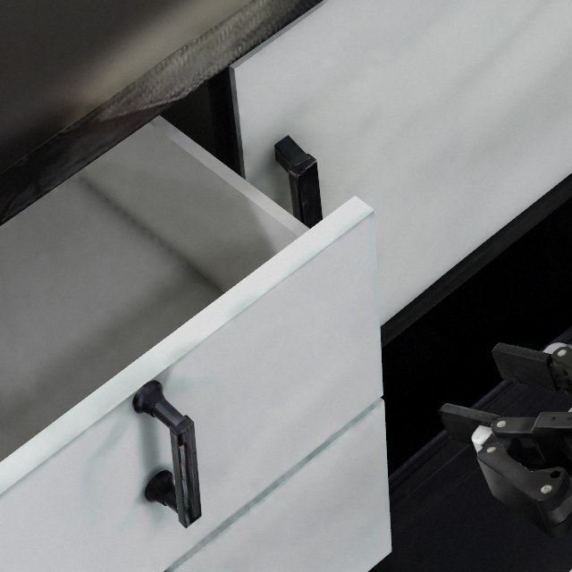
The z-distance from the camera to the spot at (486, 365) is 2.0 metres.
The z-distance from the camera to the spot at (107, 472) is 1.1 metres.
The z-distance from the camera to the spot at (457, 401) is 1.9 metres.
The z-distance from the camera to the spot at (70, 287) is 1.4 metres.
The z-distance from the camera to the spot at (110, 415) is 1.1 metres.
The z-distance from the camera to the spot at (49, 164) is 1.2 metres.
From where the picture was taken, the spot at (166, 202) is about 1.3 metres away.
